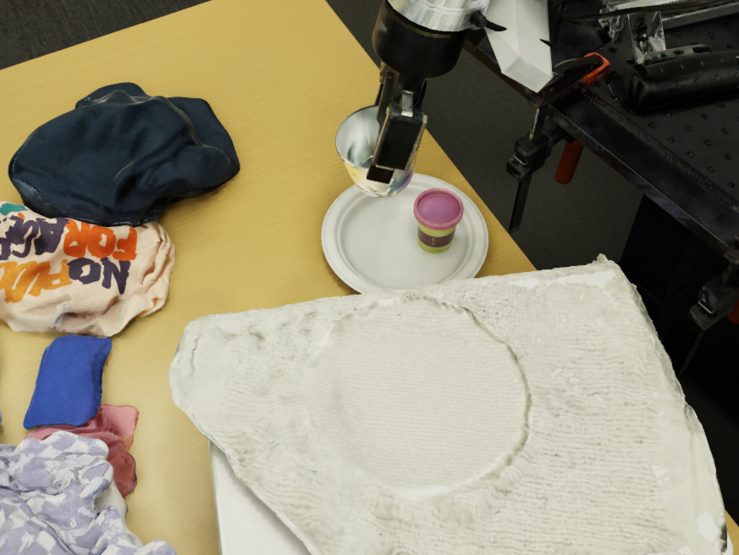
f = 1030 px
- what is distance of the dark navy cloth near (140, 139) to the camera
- 105.7 centimeters.
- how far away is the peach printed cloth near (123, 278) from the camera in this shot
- I'd estimate 102.3 centimeters.
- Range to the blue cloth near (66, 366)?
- It's about 96.6 centimeters away.
